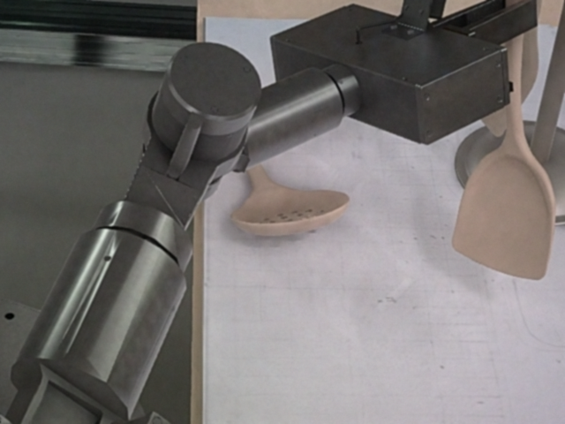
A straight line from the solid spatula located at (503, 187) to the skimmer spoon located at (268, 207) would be 0.2 m long.
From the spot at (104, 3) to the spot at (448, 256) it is 1.4 m.
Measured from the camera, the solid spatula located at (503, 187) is 1.2 m away.
